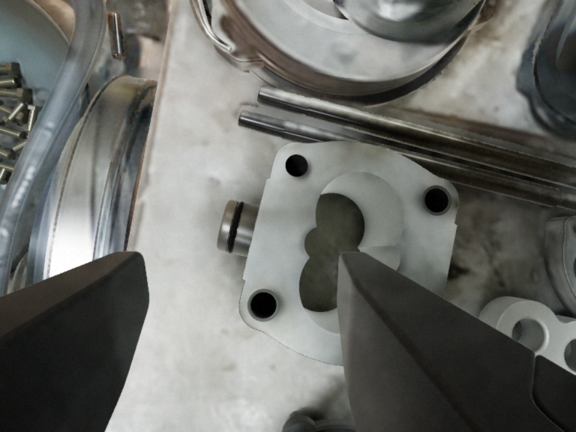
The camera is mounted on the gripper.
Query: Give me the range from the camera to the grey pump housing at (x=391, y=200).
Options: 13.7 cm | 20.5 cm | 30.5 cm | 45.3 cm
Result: 20.5 cm
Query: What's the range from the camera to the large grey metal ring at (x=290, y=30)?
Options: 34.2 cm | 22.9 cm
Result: 22.9 cm
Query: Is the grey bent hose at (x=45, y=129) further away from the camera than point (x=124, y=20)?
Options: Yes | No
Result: No
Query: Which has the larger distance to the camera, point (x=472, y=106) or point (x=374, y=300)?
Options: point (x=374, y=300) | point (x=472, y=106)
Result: point (x=472, y=106)
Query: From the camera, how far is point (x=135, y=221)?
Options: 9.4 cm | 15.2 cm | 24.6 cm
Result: 24.6 cm
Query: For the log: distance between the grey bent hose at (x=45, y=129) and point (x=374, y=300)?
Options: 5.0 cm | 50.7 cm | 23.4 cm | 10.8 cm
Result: 50.7 cm
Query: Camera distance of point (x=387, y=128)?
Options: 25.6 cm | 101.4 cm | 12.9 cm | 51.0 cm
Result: 25.6 cm
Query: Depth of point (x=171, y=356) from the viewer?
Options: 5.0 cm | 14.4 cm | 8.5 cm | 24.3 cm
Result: 24.3 cm
